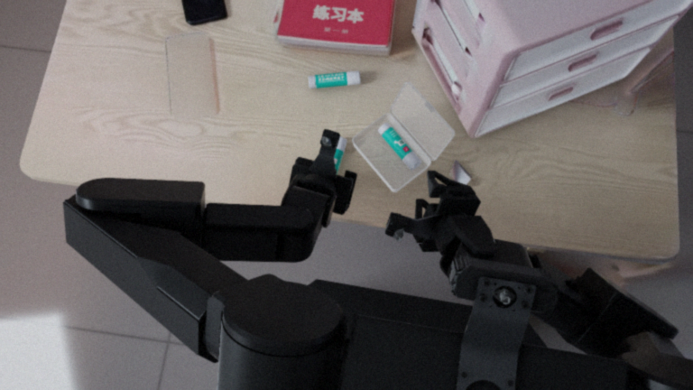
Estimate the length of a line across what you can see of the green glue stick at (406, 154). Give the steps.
Real size ≈ 7.1 cm
Edge pixels: (391, 137), (417, 166)
Size in the image = √((417 - 391)² + (166 - 137)²) = 39 px
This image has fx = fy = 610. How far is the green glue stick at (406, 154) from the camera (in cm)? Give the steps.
Distance from the camera = focal length · real size / size in the image = 610 · 7.1 / 39 = 111.1 cm
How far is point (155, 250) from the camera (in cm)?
72.0
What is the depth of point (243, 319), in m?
0.58
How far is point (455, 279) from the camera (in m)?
0.54
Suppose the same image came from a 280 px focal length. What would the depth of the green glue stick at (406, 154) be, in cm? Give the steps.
Distance from the camera = focal length · real size / size in the image = 280 · 7.1 / 39 = 51.0 cm
